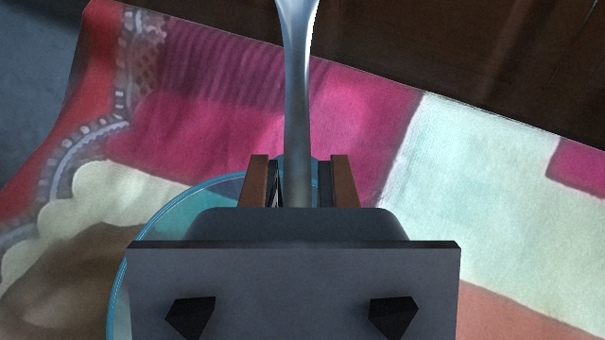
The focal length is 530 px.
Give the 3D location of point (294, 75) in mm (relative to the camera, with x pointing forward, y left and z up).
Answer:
(108, 2, 20)

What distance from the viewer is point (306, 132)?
115 millimetres

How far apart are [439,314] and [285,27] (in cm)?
7.5

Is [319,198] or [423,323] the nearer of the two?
[423,323]

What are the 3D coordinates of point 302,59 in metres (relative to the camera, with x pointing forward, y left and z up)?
(0.107, 0.000, 0.023)

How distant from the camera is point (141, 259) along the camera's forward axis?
42 mm

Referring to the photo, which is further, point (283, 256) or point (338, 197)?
point (338, 197)

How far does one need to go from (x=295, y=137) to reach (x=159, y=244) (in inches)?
2.93

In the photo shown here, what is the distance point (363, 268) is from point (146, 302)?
1.8 centimetres

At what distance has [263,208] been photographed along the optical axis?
0.194ft

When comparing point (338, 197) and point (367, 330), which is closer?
point (367, 330)

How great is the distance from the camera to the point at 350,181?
11.8cm

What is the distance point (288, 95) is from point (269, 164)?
0.068ft

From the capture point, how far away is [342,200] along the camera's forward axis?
113 mm

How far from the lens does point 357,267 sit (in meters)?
0.043

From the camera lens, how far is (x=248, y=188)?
116mm

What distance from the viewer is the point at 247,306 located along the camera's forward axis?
0.142 ft
